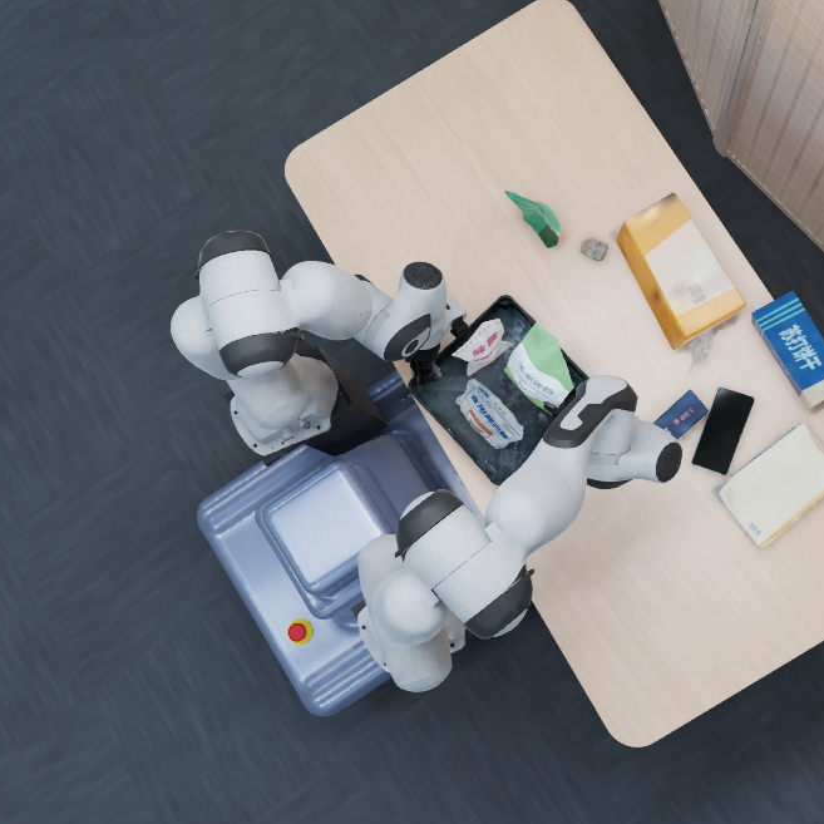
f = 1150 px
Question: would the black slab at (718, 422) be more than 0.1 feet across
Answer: yes

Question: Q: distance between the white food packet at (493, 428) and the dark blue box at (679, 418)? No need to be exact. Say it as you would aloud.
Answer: one foot

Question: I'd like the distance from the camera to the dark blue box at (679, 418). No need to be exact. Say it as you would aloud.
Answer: seven feet

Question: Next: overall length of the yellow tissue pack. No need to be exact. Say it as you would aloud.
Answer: one foot

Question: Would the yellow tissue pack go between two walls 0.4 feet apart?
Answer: no

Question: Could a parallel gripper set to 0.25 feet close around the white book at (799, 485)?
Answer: no

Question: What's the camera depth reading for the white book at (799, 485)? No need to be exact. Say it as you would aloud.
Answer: seven feet

